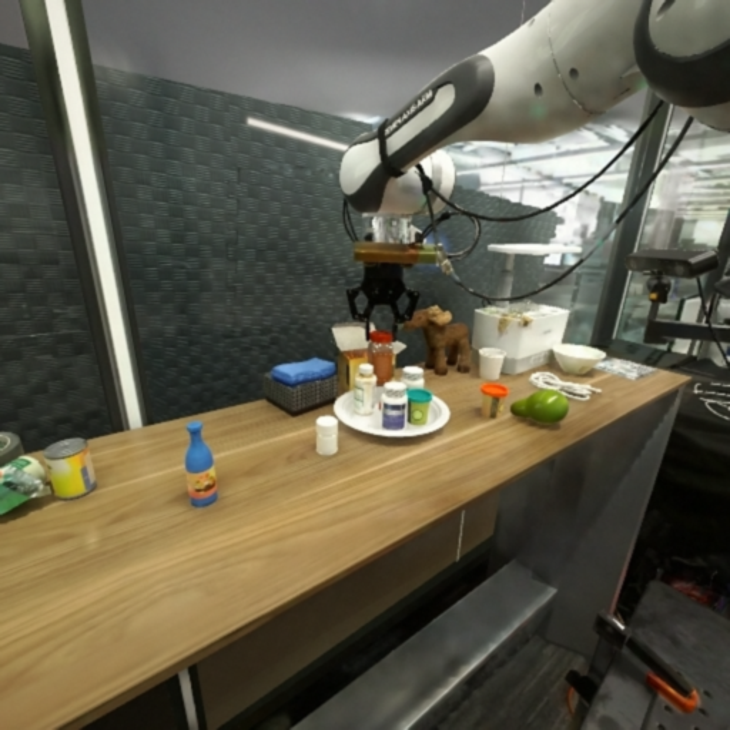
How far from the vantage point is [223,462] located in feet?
1.888

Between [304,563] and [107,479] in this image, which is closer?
[304,563]

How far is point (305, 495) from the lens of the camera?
1.669 ft

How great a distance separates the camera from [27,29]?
479 mm

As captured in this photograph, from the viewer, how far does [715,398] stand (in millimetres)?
1119

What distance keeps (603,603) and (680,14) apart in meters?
1.531

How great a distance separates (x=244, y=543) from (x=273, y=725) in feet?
3.739

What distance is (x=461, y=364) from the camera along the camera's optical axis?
3.182 ft

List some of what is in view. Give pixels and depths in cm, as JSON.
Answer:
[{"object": "white bottle", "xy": [389, 414], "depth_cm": 65.3}, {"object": "blue bottle", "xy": [201, 466], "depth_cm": 46.4}, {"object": "white bin", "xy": [505, 327], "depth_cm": 92.2}, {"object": "tin can", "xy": [64, 455], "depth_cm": 46.8}, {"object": "patterned box", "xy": [302, 399], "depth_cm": 72.0}, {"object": "brown moose plush", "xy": [431, 327], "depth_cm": 91.6}]

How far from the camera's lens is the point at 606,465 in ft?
3.666

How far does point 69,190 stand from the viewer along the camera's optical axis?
1.786 feet

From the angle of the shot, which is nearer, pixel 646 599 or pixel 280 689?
pixel 646 599

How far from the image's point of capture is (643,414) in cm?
103.3

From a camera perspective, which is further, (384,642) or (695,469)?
(384,642)

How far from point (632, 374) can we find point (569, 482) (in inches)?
16.08

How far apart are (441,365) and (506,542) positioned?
0.947m

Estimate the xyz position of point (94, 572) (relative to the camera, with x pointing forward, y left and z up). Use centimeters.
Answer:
(38.8, 27.5, -21.1)

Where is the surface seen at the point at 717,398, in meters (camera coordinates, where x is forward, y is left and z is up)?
(1.120, -1.039, -0.099)
